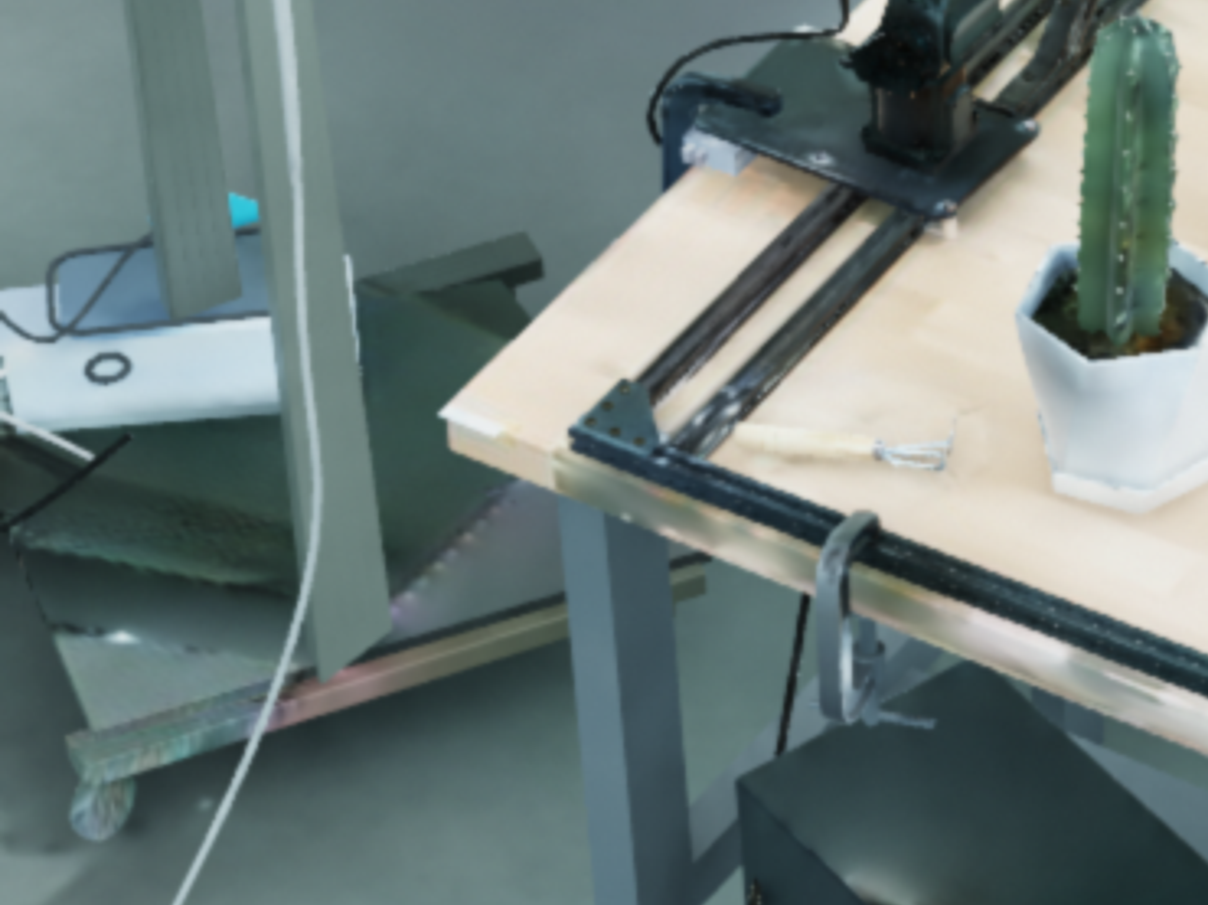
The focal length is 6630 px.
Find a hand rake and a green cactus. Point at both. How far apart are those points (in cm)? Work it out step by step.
Hand rake: pixel (765, 432), depth: about 449.2 cm
Green cactus: pixel (1121, 266), depth: about 435.1 cm
Offset across the image: about 26.6 cm
Depth offset = 449.2 - 435.1 = 14.1 cm
Total distance = sqrt(offset across the image^2 + depth offset^2) = sqrt(26.6^2 + 14.1^2) = 30.1 cm
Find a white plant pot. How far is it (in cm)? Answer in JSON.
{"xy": [1154, 413], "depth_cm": 439.9}
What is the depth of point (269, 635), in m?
5.464
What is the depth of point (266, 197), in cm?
510.9
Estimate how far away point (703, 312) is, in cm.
458.3
